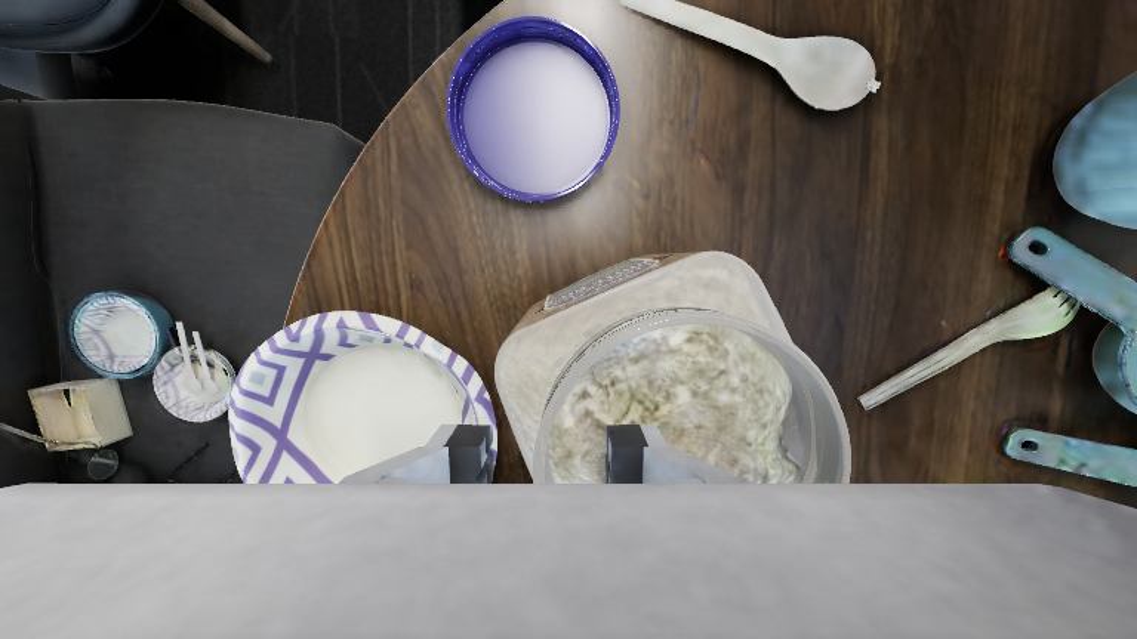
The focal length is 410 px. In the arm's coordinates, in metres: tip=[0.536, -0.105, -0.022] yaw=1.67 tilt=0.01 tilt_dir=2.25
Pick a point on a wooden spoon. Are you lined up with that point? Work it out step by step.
Wooden spoon: pixel (817, 85)
Where the gripper would land: (551, 421)
Offset right in the image: about 0.152 m
Offset up in the image: about 0.155 m
Image right, in the arm's axes = (cos(yaw), sin(yaw)) = (cos(1.67), sin(1.67)) = (-0.099, 0.995)
Image up, in the arm's axes = (-sin(yaw), cos(yaw)) = (-0.995, -0.099)
Move = offset right * image right + offset up * image up = 0.152 * (-0.099, 0.995) + 0.155 * (-0.995, -0.099) = (-0.169, 0.136) m
Target = tip + move = (0.536, -0.105) + (-0.169, 0.136) = (0.367, 0.031) m
Distance to move = sqrt((-0.169)^2 + 0.136^2) = 0.217 m
Lined up (within 0.02 m)? 0.217 >= 0.02, so no
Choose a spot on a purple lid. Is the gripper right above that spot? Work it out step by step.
Purple lid: pixel (552, 74)
Where the gripper would land: (551, 421)
Offset right in the image: about -0.001 m
Offset up in the image: about 0.160 m
Image right, in the arm's axes = (cos(yaw), sin(yaw)) = (cos(1.67), sin(1.67)) = (-0.099, 0.995)
Image up, in the arm's axes = (-sin(yaw), cos(yaw)) = (-0.995, -0.099)
Move = offset right * image right + offset up * image up = -0.001 * (-0.099, 0.995) + 0.160 * (-0.995, -0.099) = (-0.159, -0.017) m
Target = tip + move = (0.536, -0.105) + (-0.159, -0.017) = (0.377, -0.122) m
Distance to move = sqrt((-0.159)^2 + (-0.017)^2) = 0.160 m
Lined up (within 0.02 m)? 0.160 >= 0.02, so no
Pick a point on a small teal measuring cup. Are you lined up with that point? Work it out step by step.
Small teal measuring cup: pixel (1068, 454)
Where the gripper would land: (551, 421)
Offset right in the image: about 0.323 m
Offset up in the image: about -0.068 m
Image right, in the arm's axes = (cos(yaw), sin(yaw)) = (cos(1.67), sin(1.67)) = (-0.099, 0.995)
Image up, in the arm's axes = (-sin(yaw), cos(yaw)) = (-0.995, -0.099)
Move = offset right * image right + offset up * image up = 0.323 * (-0.099, 0.995) + (-0.068) * (-0.995, -0.099) = (0.036, 0.328) m
Target = tip + move = (0.536, -0.105) + (0.036, 0.328) = (0.572, 0.223) m
Distance to move = sqrt(0.036^2 + 0.328^2) = 0.330 m
Lined up (within 0.02 m)? 0.330 >= 0.02, so no
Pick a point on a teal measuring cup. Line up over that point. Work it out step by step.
Teal measuring cup: pixel (1114, 342)
Where the gripper would land: (551, 421)
Offset right in the image: about 0.326 m
Offset up in the image: about 0.006 m
Image right, in the arm's axes = (cos(yaw), sin(yaw)) = (cos(1.67), sin(1.67)) = (-0.099, 0.995)
Image up, in the arm's axes = (-sin(yaw), cos(yaw)) = (-0.995, -0.099)
Move = offset right * image right + offset up * image up = 0.326 * (-0.099, 0.995) + 0.006 * (-0.995, -0.099) = (-0.038, 0.324) m
Target = tip + move = (0.536, -0.105) + (-0.038, 0.324) = (0.498, 0.219) m
Distance to move = sqrt((-0.038)^2 + 0.324^2) = 0.326 m
Lined up to begin with (within 0.02 m)? 0.326 >= 0.02, so no
